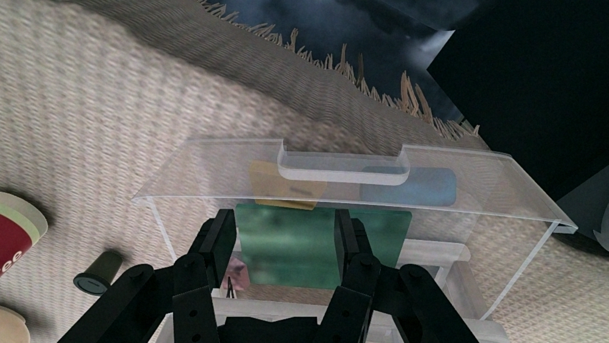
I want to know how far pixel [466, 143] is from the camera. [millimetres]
approximately 283mm
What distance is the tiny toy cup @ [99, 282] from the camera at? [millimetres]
approximately 244mm
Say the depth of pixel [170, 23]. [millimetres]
approximately 192mm
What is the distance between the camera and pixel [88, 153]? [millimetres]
approximately 205mm
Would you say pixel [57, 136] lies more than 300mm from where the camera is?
no
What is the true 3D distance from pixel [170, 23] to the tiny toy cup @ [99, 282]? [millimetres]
approximately 216mm
